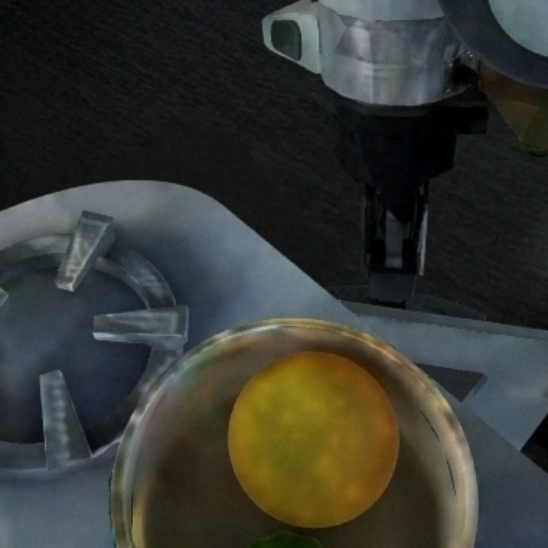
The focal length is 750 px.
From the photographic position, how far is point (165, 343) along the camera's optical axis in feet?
1.19

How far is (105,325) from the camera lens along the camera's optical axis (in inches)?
14.15

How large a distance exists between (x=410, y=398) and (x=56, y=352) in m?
0.18

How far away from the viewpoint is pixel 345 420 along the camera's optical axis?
0.26 meters

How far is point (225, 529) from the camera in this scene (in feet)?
1.00

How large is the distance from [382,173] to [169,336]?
0.517 ft

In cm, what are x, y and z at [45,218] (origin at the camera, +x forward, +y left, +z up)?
(42.7, 13.0, 3.2)

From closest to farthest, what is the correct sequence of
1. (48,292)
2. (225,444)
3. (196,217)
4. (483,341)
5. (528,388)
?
1. (225,444)
2. (48,292)
3. (196,217)
4. (483,341)
5. (528,388)

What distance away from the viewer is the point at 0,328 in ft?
1.28

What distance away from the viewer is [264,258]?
16.17 inches

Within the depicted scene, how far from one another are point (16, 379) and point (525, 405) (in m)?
0.37

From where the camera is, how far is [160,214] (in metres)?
0.43

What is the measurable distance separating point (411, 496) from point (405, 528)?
0.01 metres

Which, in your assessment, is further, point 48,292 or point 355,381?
point 48,292

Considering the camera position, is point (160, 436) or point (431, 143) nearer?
point (160, 436)

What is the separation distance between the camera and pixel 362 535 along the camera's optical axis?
304mm

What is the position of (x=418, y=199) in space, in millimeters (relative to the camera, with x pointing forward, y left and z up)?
(458, -89, 45)
